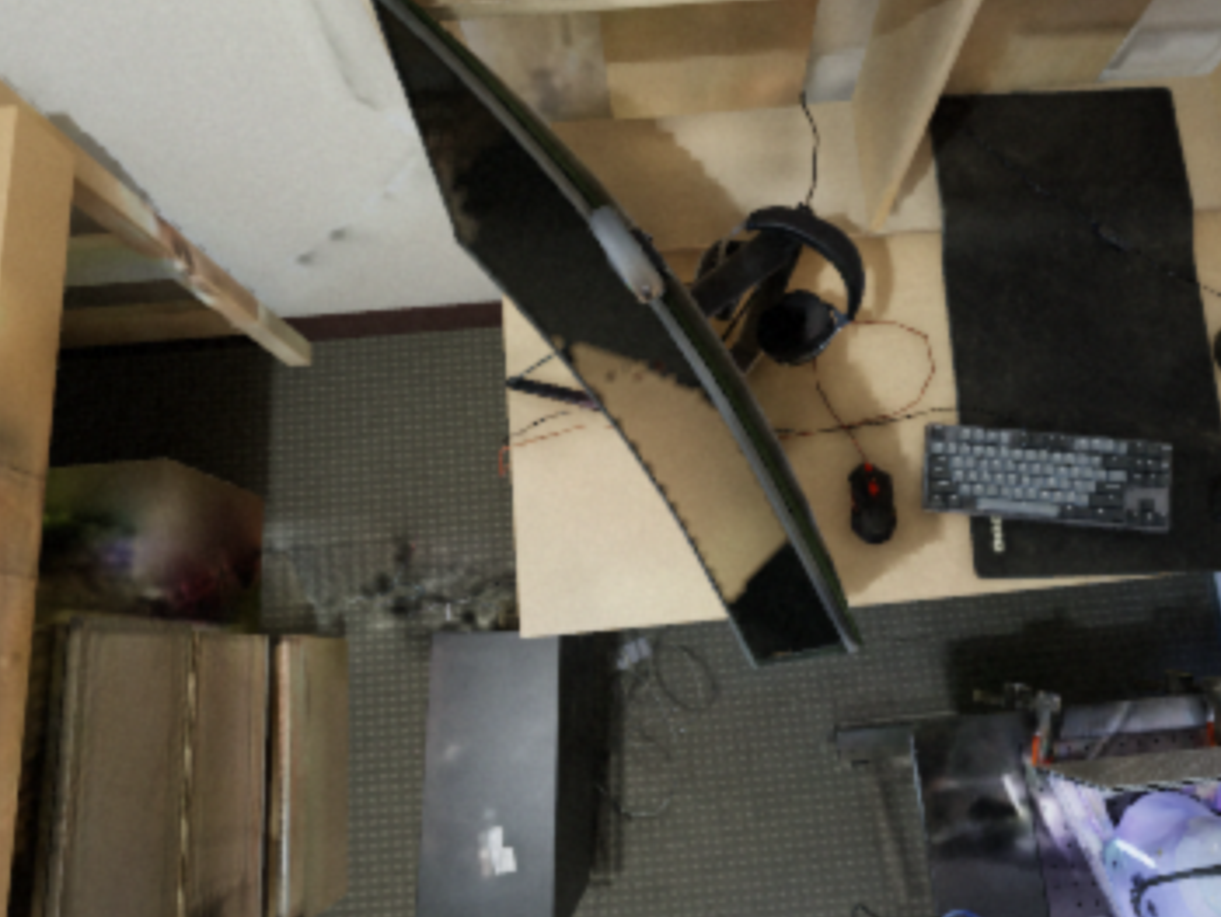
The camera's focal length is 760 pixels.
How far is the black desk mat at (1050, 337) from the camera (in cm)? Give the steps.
True span ≈ 40.4 cm
Edge pixels: (951, 348), (1206, 320)
Span in pixels = sqrt((1206 - 951)^2 + (348 - 320)^2) = 257 px
Depth = focal length * true span / span in pixels = 760 * 40.4 / 257 = 119.5 cm
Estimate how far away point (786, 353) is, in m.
1.019
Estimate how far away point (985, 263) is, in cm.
121.6
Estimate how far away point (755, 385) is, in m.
1.180
